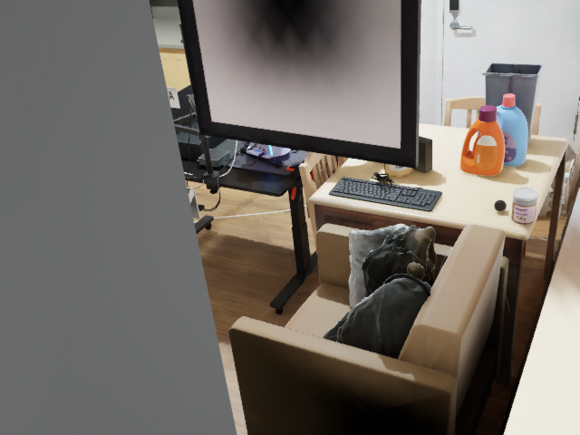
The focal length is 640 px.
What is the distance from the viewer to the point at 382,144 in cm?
154.3

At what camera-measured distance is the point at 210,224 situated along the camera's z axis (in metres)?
4.10

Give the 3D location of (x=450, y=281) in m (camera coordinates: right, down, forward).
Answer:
(0.507, 0.201, 2.012)

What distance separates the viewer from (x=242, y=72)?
164.9 cm

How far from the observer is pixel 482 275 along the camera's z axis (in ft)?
6.64

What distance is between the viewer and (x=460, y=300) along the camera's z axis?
6.330 ft

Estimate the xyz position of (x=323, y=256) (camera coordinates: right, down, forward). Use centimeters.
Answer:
(14.4, 16.7, 270.4)

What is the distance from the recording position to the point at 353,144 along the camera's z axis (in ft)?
5.24

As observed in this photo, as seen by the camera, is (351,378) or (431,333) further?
(351,378)

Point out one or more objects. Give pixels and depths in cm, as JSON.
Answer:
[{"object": "orange detergent bottle", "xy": [489, 163], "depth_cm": 268.4}, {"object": "black keyboard", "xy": [395, 198], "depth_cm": 260.7}, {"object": "clear jar", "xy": [520, 198], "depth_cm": 232.0}]

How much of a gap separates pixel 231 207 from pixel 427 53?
178.5cm

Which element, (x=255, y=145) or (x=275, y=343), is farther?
(x=255, y=145)

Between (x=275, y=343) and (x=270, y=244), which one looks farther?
(x=270, y=244)

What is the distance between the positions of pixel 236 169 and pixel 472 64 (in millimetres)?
2187

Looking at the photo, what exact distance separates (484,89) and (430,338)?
3.06 metres

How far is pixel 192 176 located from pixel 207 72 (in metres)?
1.44

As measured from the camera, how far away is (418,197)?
2591mm

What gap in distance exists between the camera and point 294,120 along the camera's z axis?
1.64 meters
